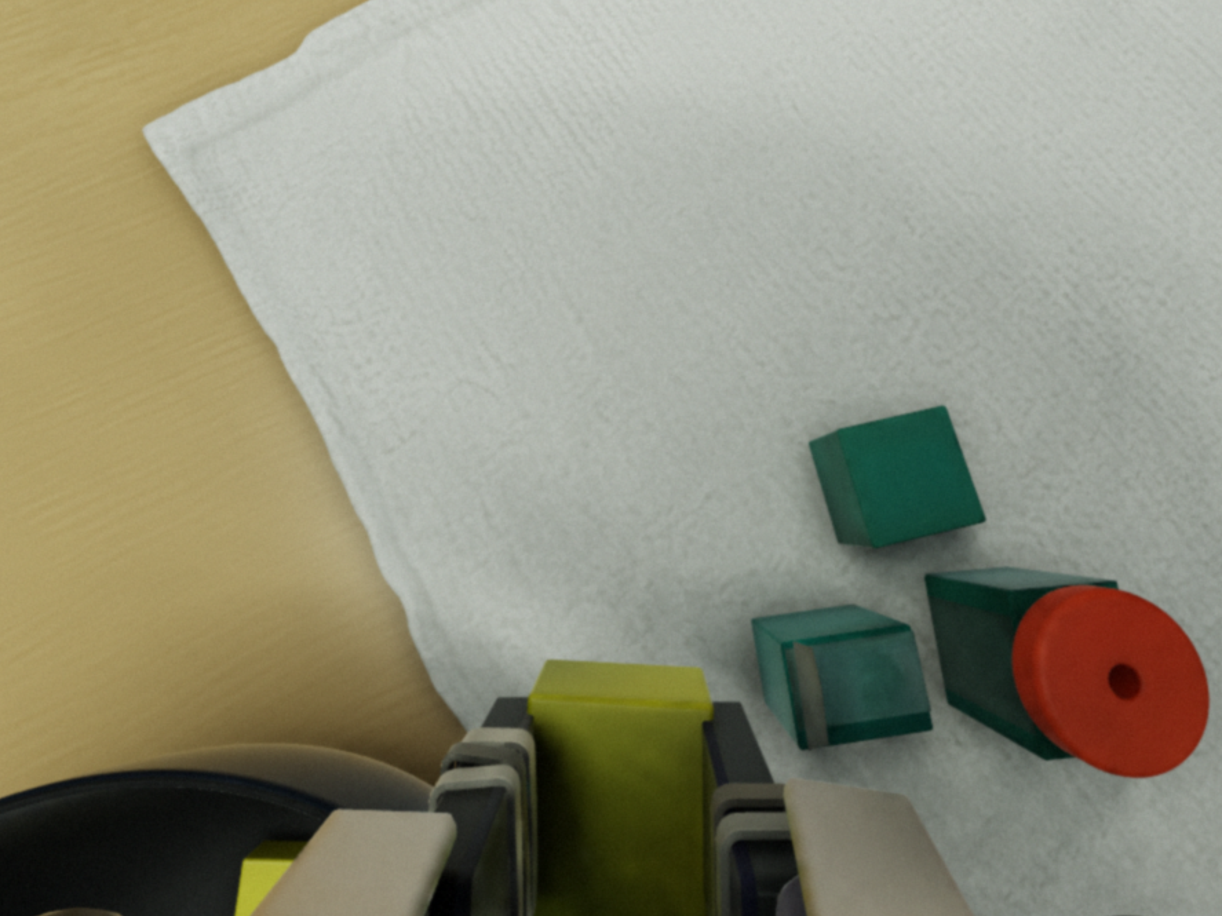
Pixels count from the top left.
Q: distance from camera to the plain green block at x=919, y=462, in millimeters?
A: 148mm.
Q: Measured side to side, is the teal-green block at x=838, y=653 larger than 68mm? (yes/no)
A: No.
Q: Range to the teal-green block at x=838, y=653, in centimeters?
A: 13.0cm.
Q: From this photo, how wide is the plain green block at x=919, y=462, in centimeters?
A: 3.8cm.
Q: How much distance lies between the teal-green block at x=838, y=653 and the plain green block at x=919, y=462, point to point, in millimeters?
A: 53mm.
